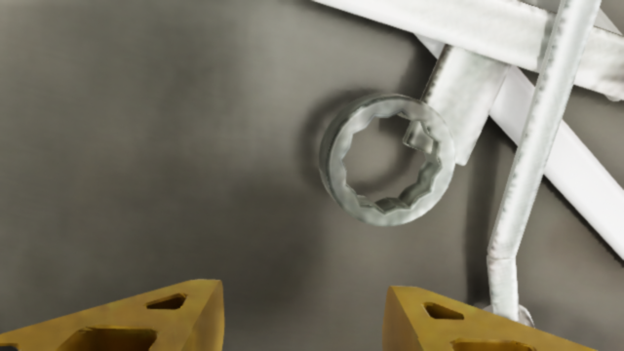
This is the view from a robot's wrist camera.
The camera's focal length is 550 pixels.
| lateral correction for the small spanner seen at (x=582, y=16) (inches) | 2.7 right |
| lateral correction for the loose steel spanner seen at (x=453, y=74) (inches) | 1.6 right |
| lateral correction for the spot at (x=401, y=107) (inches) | 1.0 right |
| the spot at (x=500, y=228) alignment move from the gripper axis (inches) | 2.4 right / 1.3 down |
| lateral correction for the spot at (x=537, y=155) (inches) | 2.6 right |
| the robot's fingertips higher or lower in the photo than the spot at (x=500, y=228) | lower |
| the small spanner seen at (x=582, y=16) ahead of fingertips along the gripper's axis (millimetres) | 65 |
